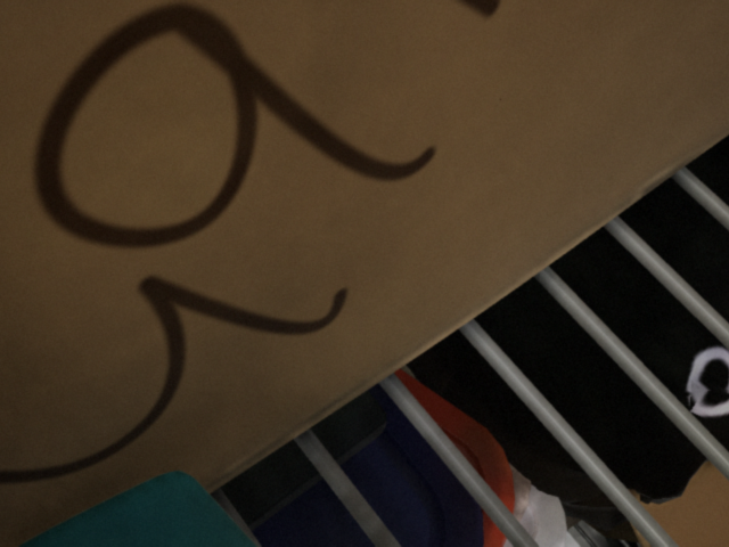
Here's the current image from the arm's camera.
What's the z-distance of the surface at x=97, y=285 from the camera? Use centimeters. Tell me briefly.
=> Along the camera's viewing axis, the surface at x=97, y=285 is 11.1 centimeters out.
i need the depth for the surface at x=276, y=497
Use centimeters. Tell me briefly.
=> The distance from the camera to the surface at x=276, y=497 is 53.0 centimeters.
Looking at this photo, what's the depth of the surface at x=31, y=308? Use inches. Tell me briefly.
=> The distance from the camera to the surface at x=31, y=308 is 4.2 inches.
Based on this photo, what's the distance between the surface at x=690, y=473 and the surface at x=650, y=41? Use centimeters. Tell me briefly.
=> The distance separating the surface at x=690, y=473 and the surface at x=650, y=41 is roughly 44.2 centimeters.
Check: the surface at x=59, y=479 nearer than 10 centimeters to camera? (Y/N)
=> N
